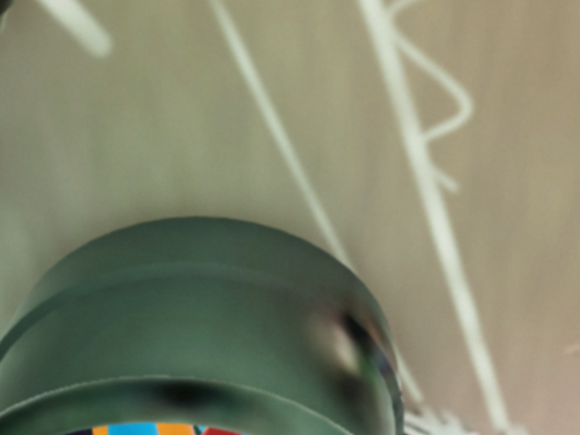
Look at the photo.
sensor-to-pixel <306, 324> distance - 117 mm.
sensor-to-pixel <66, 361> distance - 106 mm.
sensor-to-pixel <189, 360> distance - 104 mm.
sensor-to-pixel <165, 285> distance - 115 mm.
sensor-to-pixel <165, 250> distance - 119 mm.
